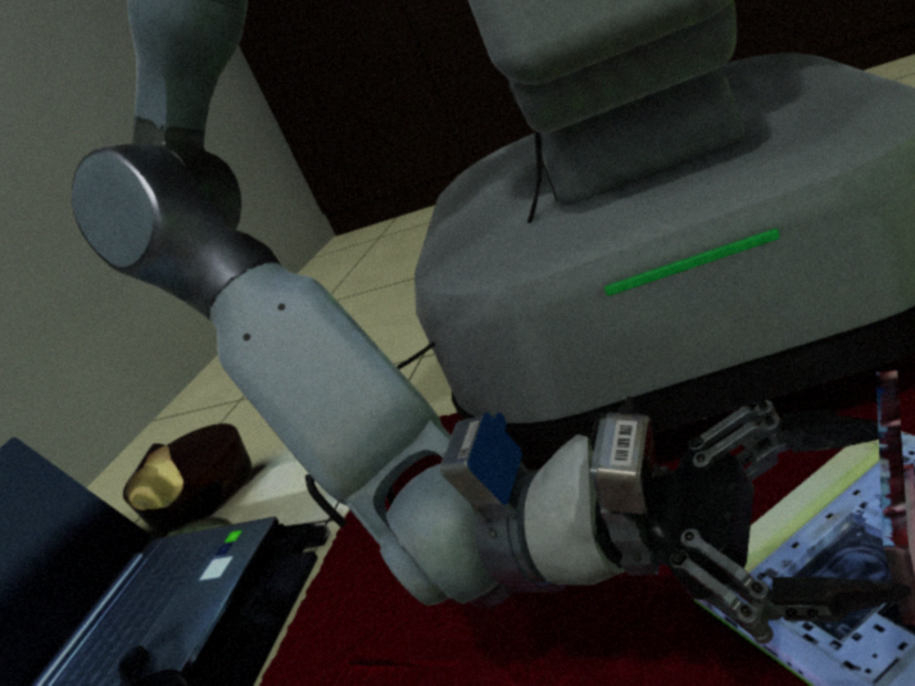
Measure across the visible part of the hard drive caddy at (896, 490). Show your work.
Real size ~ 12.3 cm
Endpoints: (888, 371), (907, 624)
Apparent size = sqrt((907 - 888)**2 + (624 - 371)**2) = 254 px
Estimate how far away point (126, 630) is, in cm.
87.1
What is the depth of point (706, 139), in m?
0.77
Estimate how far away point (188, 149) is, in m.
0.64
